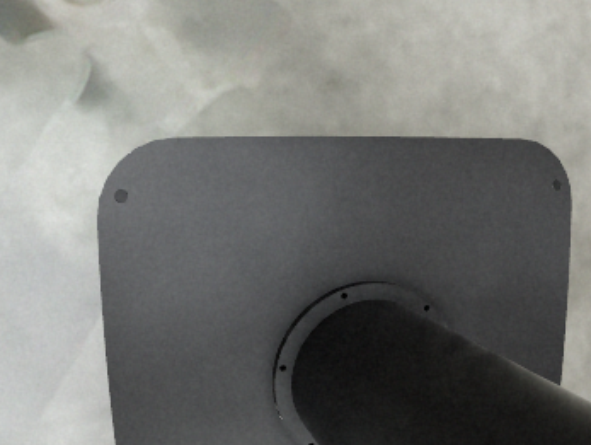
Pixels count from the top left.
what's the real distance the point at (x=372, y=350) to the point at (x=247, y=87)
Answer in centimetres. 59.2
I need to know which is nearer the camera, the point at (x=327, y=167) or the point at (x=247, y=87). point at (x=327, y=167)
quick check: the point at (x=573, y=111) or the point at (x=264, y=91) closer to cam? point at (x=264, y=91)
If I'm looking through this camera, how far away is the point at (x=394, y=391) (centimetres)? 45.2
